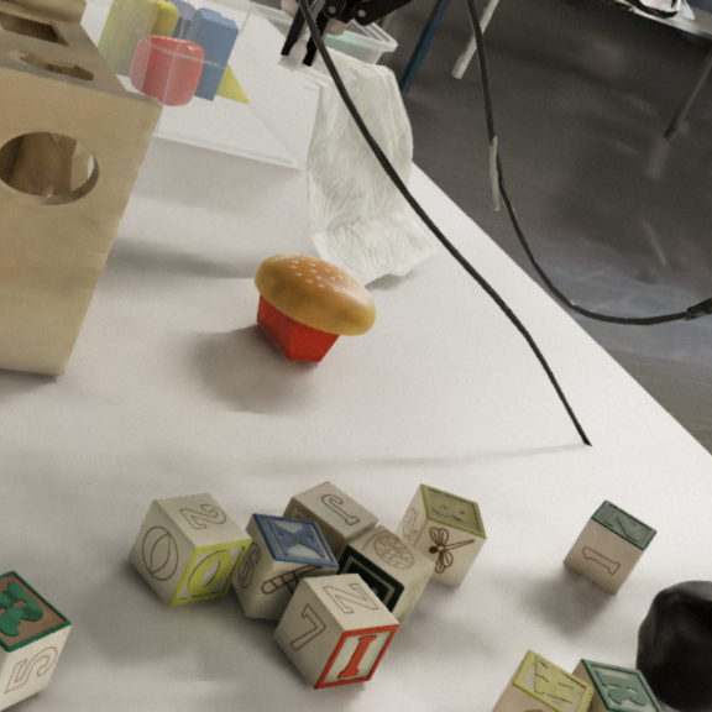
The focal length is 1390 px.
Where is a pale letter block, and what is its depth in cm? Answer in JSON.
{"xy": [329, 643], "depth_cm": 51.9}
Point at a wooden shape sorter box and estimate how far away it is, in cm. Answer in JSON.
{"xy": [14, 288], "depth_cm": 61.7}
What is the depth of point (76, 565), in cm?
53.6
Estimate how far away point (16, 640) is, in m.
0.440
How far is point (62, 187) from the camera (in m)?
0.664
